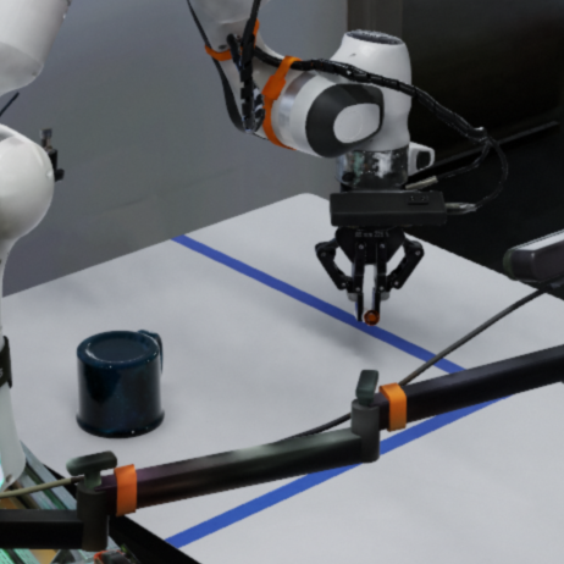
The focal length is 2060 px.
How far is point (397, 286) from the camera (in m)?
2.501
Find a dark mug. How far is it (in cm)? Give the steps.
Position in the image: (110, 372)
Endpoints: (120, 330), (120, 437)
Apparent size = 437 - 330 = 107 px
Real size ≈ 13.0 cm
Depth = focal length · real size / apparent size = 2060 · 13.0 / 107 = 250.3 cm
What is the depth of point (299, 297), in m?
2.729
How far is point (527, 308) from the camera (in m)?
2.707
